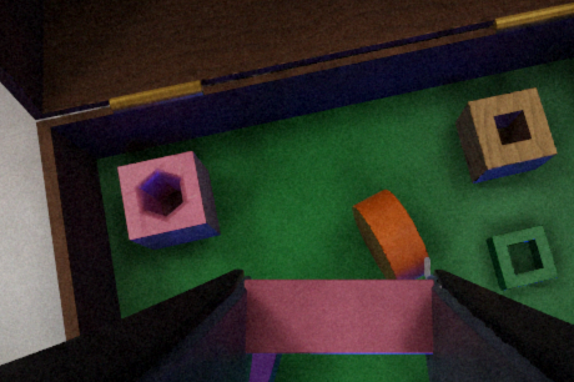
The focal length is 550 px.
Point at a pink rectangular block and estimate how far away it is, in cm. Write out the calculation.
Location: (351, 325)
Edge pixels: (247, 316), (431, 316)
Size in pixels = 431 − 247 = 184 px
Actual size ≈ 2.9 cm
Depth = focal length × actual size ÷ size in pixels = 550 × 2.9 ÷ 184 = 8.7 cm
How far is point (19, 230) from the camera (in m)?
0.213
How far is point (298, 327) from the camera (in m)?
0.085
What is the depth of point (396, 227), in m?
0.176
